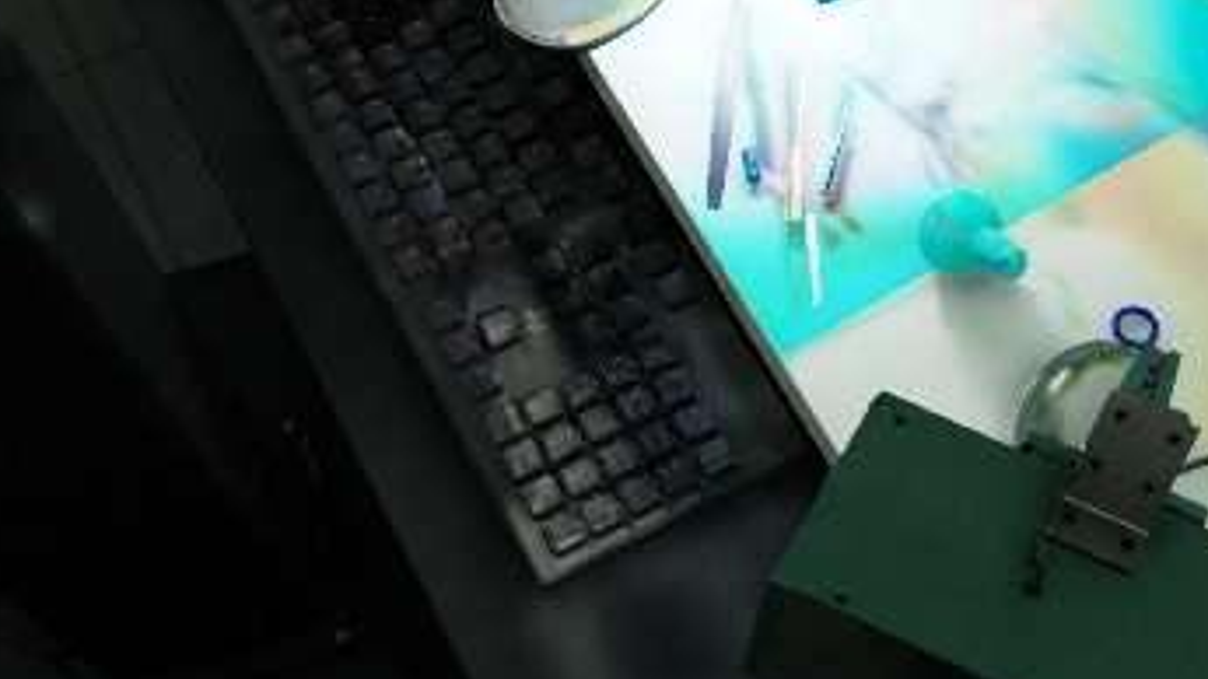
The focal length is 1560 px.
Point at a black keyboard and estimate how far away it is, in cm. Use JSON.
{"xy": [516, 229], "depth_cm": 87.3}
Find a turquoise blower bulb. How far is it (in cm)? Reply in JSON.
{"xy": [957, 243], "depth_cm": 66.9}
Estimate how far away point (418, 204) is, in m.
0.87
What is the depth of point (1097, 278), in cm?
70.2
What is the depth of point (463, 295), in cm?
86.2
